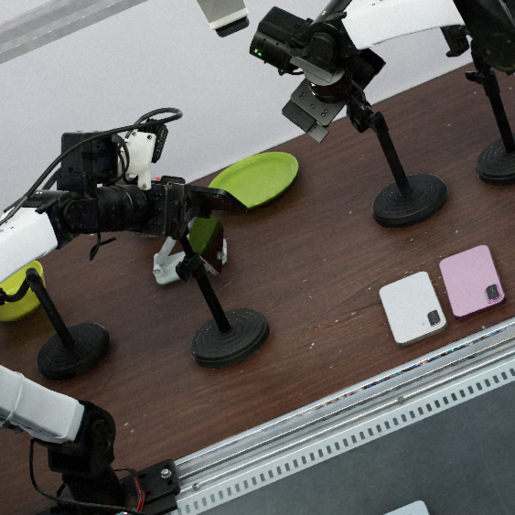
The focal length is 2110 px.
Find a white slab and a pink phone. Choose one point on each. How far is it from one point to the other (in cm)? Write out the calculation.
White slab: at (413, 324), depth ≈ 275.7 cm
Pink phone: at (477, 271), depth ≈ 280.1 cm
Difference across the image ≈ 11.3 cm
Depth difference = 280.1 − 275.7 = 4.4 cm
Straight-line distance = √(difference across the image² + depth difference²) = √(11.3² + 4.4²) = 12.1 cm
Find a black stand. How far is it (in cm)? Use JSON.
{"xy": [241, 330], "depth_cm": 287.4}
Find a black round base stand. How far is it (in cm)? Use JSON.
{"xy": [410, 192], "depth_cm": 300.3}
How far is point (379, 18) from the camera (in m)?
2.602
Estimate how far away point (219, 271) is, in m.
3.018
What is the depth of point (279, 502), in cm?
256.1
